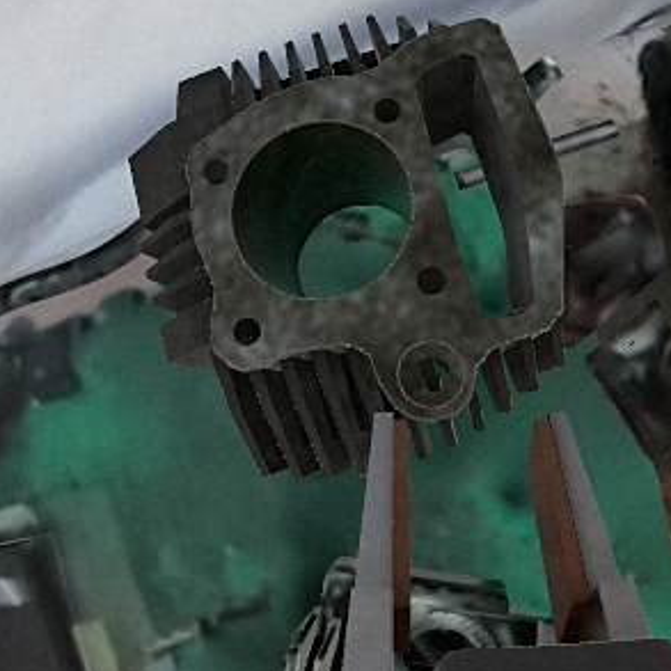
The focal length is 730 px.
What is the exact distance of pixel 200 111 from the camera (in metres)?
0.224

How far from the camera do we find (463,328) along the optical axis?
0.666ft

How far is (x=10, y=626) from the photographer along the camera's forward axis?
0.964ft

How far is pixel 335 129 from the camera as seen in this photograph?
0.220 m

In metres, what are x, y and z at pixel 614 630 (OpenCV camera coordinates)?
(0.041, 0.044, 0.096)

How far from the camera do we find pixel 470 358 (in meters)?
0.202

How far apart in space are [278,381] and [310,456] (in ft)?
0.100

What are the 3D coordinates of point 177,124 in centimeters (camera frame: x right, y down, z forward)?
(-5.2, -6.8, 22.6)

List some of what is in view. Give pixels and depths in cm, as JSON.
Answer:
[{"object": "dark finned cylinder block", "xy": [227, 168], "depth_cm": 22.0}]

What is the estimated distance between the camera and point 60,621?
30.1 centimetres

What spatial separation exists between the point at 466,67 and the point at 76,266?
7.68 inches

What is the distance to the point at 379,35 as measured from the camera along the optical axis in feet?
0.727

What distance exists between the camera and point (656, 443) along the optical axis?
10.57 inches
